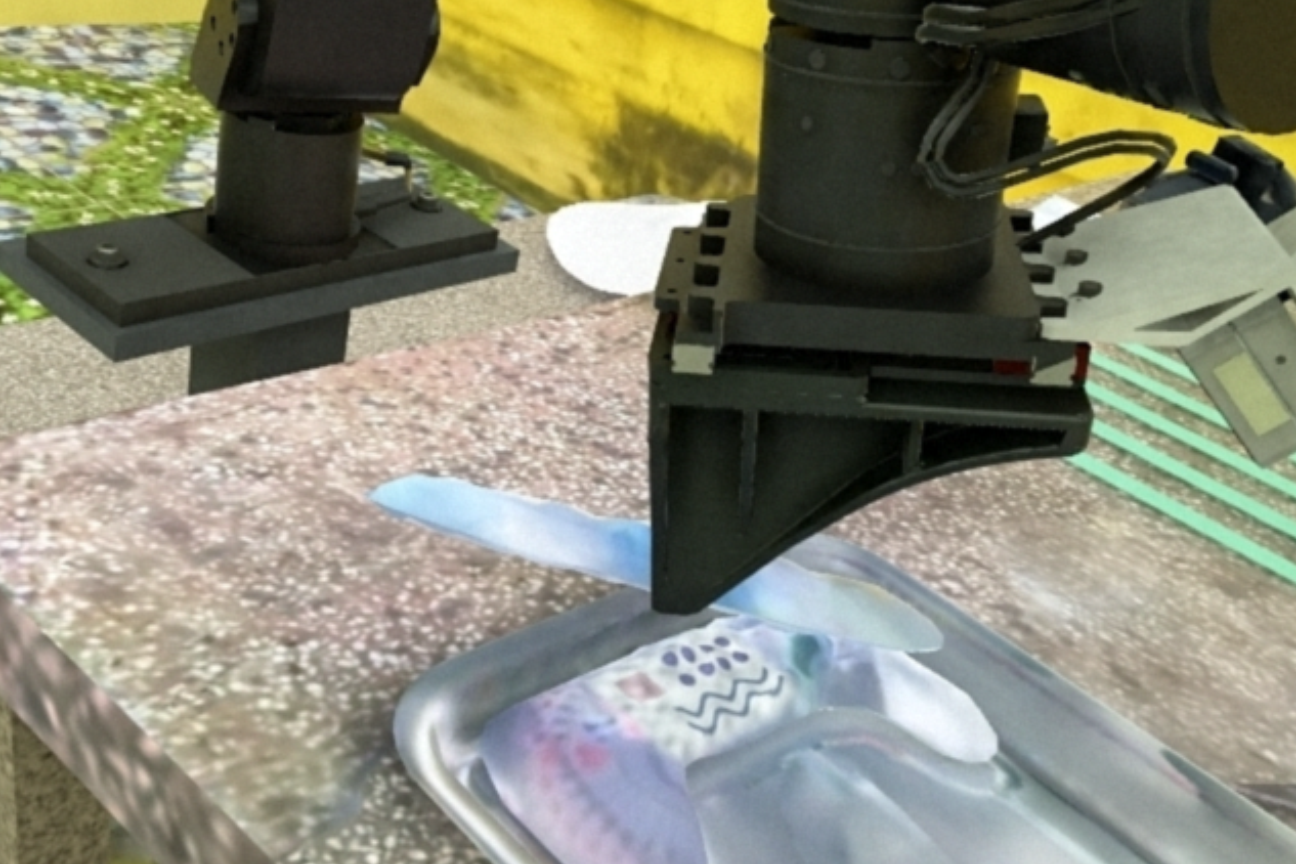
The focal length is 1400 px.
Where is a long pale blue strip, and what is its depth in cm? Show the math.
Position in the image: (625, 562)
Endpoints: (505, 552), (519, 493)
Apparent size = √((519 − 505)² + (552 − 493)²) = 61 px
Real size ≈ 1.8 cm
Depth = focal length × real size / apparent size = 1400 × 1.8 / 61 = 41.3 cm
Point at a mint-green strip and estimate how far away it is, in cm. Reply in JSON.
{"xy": [1268, 519], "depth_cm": 61.4}
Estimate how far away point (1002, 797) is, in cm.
41.8
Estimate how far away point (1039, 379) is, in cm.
30.8
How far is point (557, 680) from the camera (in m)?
0.416
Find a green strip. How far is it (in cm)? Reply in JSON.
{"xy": [1256, 471], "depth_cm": 65.4}
